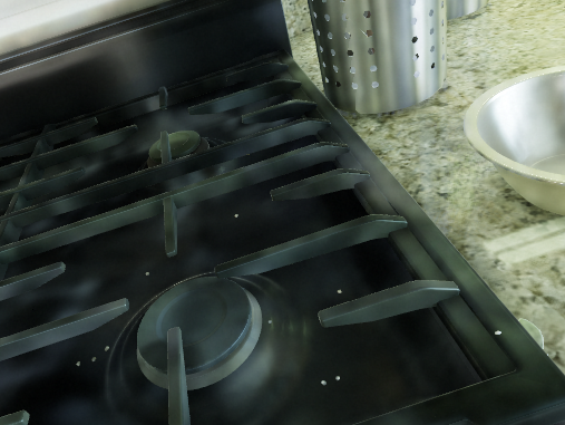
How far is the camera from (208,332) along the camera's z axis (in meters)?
0.276

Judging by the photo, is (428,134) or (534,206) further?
(428,134)

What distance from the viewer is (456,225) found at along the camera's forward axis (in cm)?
29.9

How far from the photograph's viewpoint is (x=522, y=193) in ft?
0.934

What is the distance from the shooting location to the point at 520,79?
32.7 cm

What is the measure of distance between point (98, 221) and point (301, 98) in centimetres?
22.7

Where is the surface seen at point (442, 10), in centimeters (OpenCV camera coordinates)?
(13.6, -17.1, 40.6)

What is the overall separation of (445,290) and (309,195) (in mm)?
123

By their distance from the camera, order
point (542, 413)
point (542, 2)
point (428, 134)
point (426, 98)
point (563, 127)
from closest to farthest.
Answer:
point (542, 413), point (563, 127), point (428, 134), point (426, 98), point (542, 2)

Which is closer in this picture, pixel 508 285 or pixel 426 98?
pixel 508 285

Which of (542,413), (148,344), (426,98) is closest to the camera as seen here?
(542,413)

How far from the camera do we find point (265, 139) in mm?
394

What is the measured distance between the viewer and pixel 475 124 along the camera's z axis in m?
0.297

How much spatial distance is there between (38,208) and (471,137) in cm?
33.4

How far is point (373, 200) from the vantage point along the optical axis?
30.8 centimetres

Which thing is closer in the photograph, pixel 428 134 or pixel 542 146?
pixel 542 146

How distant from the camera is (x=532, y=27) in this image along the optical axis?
508 millimetres

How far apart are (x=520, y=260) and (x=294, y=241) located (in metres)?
0.127

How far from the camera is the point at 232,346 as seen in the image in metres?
0.268

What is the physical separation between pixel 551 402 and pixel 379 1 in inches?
12.16

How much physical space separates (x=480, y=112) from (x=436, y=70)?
0.132m

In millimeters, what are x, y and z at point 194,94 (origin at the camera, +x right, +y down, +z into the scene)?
(-108, -144, 568)

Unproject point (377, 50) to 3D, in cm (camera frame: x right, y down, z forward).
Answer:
(7.9, -13.6, 39.9)
